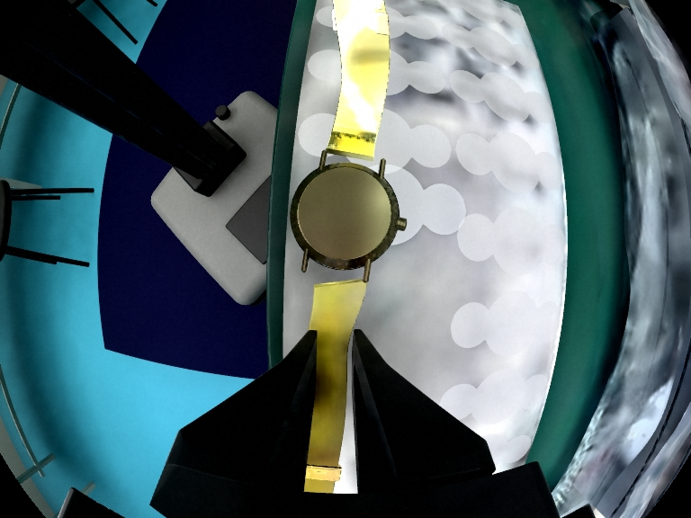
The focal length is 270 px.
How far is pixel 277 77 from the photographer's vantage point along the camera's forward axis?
848 millimetres

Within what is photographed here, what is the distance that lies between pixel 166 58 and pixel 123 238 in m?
0.860

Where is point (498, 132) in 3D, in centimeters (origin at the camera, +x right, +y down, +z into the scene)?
(8.7, -7.2, 12.6)

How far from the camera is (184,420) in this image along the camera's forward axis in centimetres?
86.5

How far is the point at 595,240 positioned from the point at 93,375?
170.4 centimetres

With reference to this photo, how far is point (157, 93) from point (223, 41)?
0.930 meters

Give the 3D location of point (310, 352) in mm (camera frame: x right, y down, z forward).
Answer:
(-11, 30, 84)

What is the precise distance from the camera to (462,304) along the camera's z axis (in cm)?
12.7

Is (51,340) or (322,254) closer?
(322,254)

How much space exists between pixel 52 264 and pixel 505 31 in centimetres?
181.8

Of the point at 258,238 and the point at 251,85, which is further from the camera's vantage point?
the point at 251,85

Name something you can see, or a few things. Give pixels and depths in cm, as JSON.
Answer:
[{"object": "clear plastic bag", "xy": [643, 327], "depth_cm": 10.1}]

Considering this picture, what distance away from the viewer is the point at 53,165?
83.0 centimetres

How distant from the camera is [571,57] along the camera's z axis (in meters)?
0.130

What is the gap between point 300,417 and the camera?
0.086 metres

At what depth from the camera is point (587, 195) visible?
0.131m

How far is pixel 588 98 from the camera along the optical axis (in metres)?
0.130
